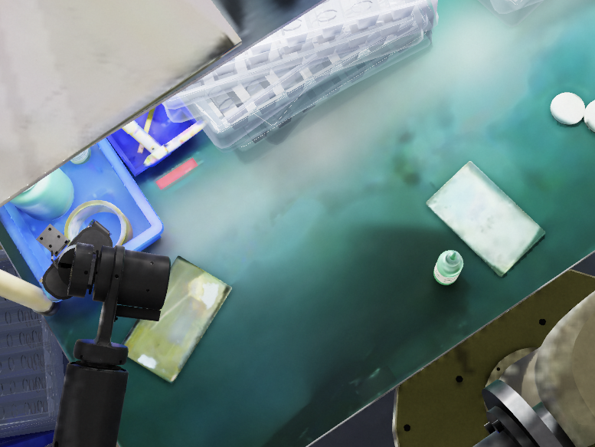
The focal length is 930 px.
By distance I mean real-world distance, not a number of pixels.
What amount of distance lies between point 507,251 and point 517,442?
58.2 cm

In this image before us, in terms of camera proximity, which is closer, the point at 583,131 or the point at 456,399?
the point at 583,131

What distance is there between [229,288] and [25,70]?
0.511 m

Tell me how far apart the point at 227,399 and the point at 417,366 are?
0.272 m

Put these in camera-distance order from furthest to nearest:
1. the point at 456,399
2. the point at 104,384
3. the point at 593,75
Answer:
the point at 456,399 > the point at 593,75 > the point at 104,384

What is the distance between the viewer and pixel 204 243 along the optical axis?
1376mm

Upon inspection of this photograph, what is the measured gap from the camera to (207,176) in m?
1.400

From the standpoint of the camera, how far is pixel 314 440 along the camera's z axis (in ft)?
4.256

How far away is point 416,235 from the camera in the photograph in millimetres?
1357

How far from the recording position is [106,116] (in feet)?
3.029

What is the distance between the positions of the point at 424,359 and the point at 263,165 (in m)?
0.373

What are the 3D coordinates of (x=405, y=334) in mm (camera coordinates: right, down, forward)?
(154, 158, 1324)

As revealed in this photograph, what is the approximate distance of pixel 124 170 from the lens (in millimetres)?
1335

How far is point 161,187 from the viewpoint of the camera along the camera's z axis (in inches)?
55.14

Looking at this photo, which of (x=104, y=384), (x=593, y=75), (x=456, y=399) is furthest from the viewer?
(x=456, y=399)

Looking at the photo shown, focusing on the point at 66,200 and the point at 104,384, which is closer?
the point at 104,384

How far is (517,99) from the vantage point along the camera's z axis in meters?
1.397

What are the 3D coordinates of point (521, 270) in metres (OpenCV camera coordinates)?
(0.323, 0.067, 1.335)

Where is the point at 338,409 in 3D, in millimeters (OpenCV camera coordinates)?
(57, 261, 1305)

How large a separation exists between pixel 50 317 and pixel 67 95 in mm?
523

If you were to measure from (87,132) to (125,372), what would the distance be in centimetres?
25.9

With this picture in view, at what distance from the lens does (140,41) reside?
0.940 m

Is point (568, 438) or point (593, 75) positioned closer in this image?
point (568, 438)
